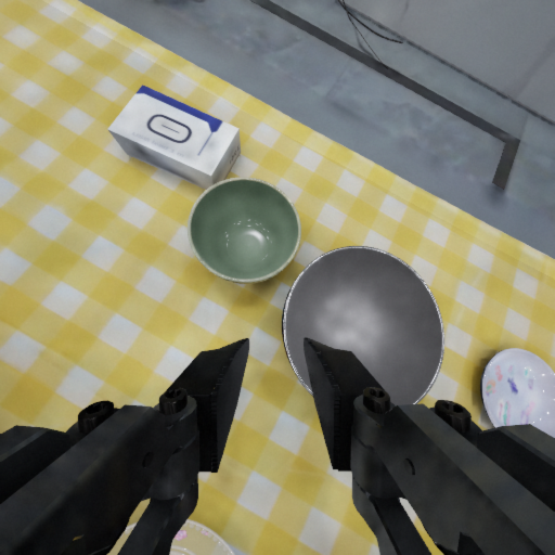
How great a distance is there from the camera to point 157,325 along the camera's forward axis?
0.647ft

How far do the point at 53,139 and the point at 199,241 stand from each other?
213 mm

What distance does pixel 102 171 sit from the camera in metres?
0.222

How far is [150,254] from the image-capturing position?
0.686 ft

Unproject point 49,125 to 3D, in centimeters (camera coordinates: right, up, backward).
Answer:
(-25.0, 16.7, -22.6)

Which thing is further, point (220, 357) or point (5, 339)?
point (5, 339)

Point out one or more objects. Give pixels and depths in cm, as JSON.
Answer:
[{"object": "green ceramic bowl", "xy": [235, 235], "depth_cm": 21.8}, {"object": "small white box", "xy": [184, 153], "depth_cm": 20.1}]

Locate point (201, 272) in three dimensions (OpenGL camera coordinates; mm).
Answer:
(-78, 5, -211)

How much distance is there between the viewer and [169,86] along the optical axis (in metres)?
0.254

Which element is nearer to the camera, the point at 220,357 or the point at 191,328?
the point at 220,357

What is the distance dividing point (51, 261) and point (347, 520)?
0.361 meters

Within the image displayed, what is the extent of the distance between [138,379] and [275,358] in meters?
0.126

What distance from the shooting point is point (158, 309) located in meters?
0.200

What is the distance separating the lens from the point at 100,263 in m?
0.202

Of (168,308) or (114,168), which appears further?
(114,168)

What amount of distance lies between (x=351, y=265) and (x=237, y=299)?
115 mm

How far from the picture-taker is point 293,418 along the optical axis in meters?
0.194

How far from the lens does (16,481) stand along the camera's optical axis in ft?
0.086
